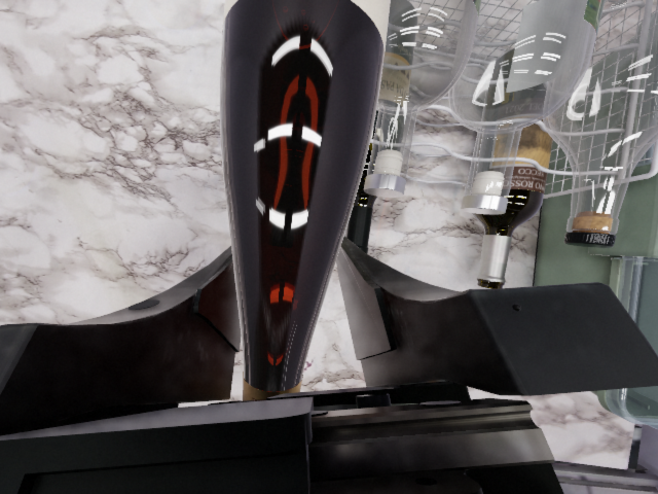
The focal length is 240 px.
(1) I want to know how far the dark wine bottle at (289,198) is from the camera. Report lengths in inches. No need to be exact. Say it as you would aloud.
Solution: Four inches.
(2) Compute the norm of the vector from the spot at pixel (30,71) to the spot at pixel (390,211). Report lengths in inches. No need to be exact. Say it as you would aloud.
Solution: Twenty-one inches.
(3) Is the spot at pixel (183,399) nearer to the point the photo was taken from than the spot at pixel (11,70)? (yes/no)
Solution: Yes.
(4) Along the viewing direction, how far away is the white wire rack at (550,171)? Report lengths in inches. No need to be exact. Say it as you would aloud.
Solution: Eleven inches.
(5) hey which is further back, the spot at pixel (463,398) or the spot at pixel (8,198)
Solution: The spot at pixel (8,198).
(6) In this picture, how far from the camera is the spot at pixel (437,139)? Report lengths in inches. No need to be exact. Say it as you would aloud.
Solution: Fifteen inches.
